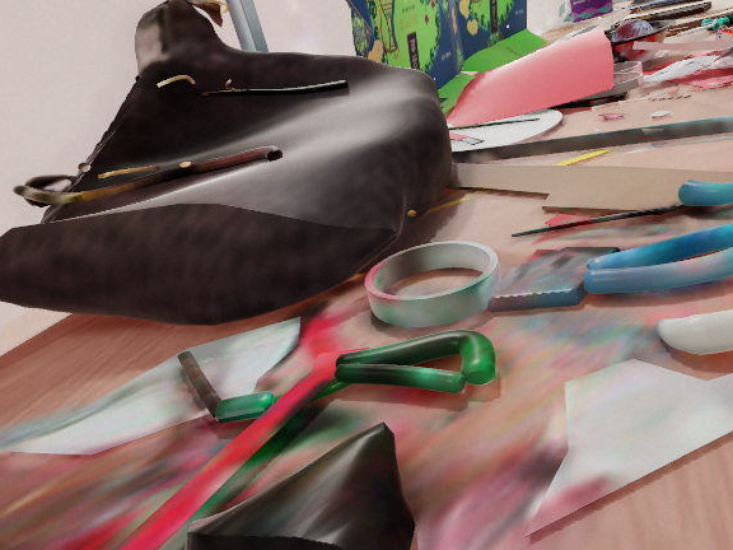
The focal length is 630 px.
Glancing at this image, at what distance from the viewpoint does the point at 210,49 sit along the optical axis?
0.604 m

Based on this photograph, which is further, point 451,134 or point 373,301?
point 451,134

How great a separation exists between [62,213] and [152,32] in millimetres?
213

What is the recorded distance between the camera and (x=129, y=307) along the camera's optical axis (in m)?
0.414

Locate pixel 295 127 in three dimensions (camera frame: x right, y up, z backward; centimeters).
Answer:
(-6.1, 12.6, -54.1)

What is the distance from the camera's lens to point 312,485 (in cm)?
20.4

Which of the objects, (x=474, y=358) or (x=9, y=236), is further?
(x=9, y=236)

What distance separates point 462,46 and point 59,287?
99.5 centimetres

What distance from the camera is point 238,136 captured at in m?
0.569

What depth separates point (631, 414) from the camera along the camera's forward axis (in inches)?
9.16

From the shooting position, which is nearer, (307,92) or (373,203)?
(373,203)

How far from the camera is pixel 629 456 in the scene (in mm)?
214

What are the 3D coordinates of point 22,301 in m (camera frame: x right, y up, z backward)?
(-0.235, -0.018, -0.422)

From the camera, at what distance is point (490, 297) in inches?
13.38

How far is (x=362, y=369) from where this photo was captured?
29.0 cm

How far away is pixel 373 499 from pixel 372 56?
75.6 cm

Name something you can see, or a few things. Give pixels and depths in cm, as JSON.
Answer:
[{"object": "blue pliers", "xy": [635, 269], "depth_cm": 31.1}, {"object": "tape roll", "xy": [406, 260], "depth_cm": 40.1}, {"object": "green scissors", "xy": [390, 368], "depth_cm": 28.4}]

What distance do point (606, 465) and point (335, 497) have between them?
9.0 centimetres
